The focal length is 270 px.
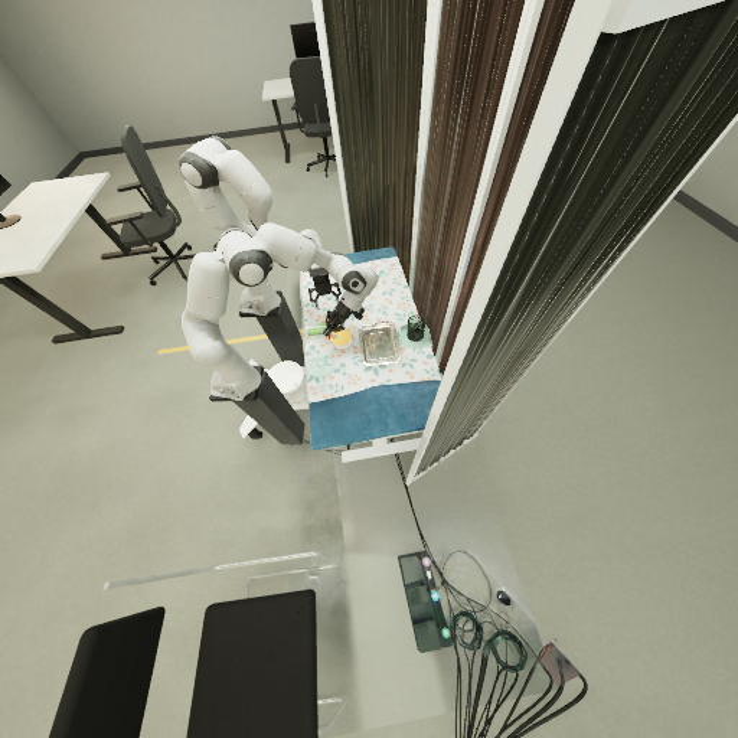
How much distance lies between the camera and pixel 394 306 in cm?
146.4

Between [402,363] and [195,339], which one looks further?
[402,363]

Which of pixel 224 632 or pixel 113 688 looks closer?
pixel 113 688

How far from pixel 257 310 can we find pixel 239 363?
1.570ft

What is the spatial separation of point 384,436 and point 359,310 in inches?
21.47

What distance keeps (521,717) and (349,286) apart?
1.92m

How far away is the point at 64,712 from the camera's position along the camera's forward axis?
2.062ft

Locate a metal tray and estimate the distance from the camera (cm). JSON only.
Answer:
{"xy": [378, 349], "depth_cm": 131.9}

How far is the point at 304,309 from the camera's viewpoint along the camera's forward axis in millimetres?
1491

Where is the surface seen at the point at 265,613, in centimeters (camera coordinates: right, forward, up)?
(-38.2, 101.5, -90.5)

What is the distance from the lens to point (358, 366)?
1.28 meters

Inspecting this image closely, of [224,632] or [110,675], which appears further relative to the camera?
[224,632]

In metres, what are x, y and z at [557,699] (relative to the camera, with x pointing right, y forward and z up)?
(0.801, 1.168, -1.410)

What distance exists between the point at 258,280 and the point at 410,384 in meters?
0.73

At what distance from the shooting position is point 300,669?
3.059ft

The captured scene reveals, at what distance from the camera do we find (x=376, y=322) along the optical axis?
1.41 metres

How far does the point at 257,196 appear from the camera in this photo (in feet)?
3.17

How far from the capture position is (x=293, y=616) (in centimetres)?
100.6
